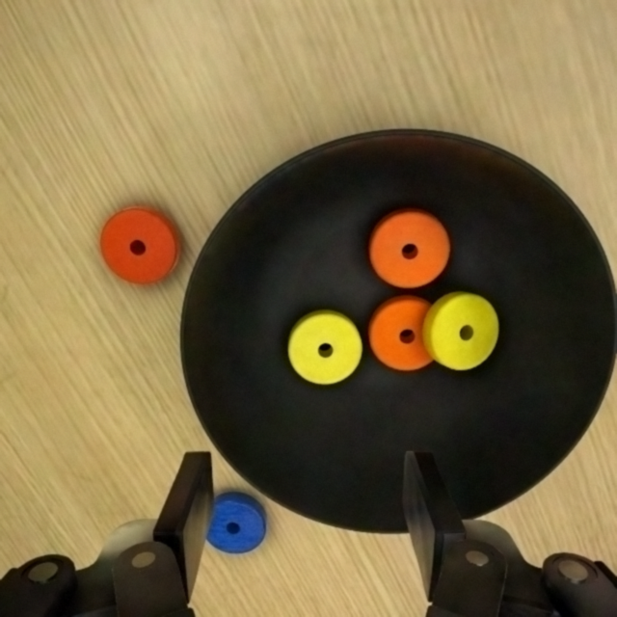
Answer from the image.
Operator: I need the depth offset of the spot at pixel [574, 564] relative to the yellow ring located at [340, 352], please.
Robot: -163 mm
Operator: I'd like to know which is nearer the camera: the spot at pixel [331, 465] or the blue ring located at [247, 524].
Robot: The spot at pixel [331, 465]
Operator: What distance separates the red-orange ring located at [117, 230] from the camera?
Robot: 268 mm
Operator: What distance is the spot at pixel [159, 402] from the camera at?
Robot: 308 mm
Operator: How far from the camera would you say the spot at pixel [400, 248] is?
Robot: 259 mm
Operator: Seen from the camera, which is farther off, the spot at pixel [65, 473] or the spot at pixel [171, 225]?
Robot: The spot at pixel [65, 473]
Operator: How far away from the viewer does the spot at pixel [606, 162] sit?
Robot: 257 mm
